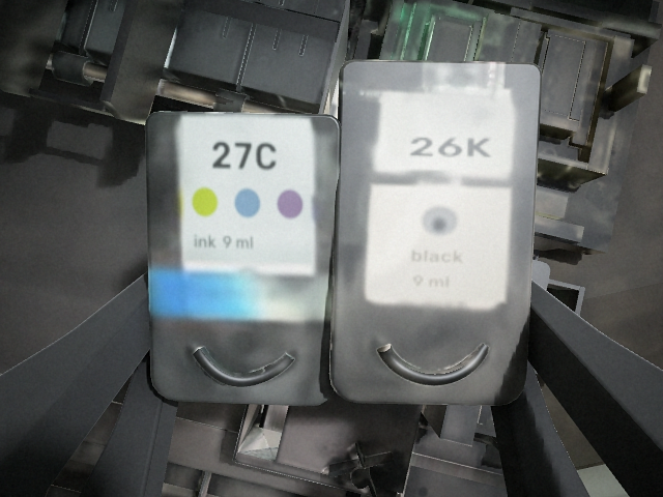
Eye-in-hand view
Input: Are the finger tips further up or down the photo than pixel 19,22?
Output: Down
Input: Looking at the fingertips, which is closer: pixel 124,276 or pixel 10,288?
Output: Pixel 124,276
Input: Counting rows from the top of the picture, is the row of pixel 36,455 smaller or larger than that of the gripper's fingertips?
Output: Larger
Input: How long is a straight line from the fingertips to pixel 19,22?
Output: 11.5cm
